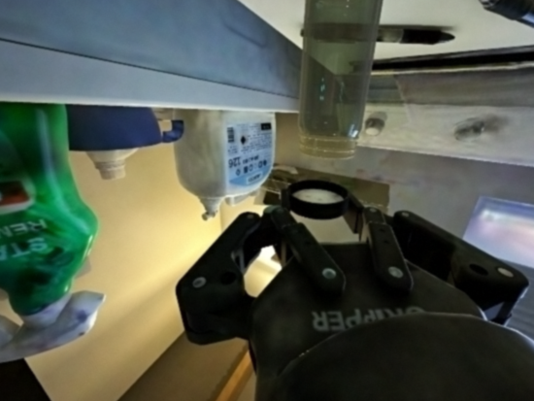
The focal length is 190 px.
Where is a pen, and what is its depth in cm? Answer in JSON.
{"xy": [411, 35], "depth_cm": 16.9}
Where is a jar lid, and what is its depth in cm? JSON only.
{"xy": [308, 196], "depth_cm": 16.3}
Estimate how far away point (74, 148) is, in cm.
20.8
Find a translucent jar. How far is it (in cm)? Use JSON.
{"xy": [341, 59], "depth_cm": 10.7}
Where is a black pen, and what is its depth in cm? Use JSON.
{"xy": [525, 9], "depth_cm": 12.0}
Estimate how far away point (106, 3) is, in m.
0.152
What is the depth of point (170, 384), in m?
1.068
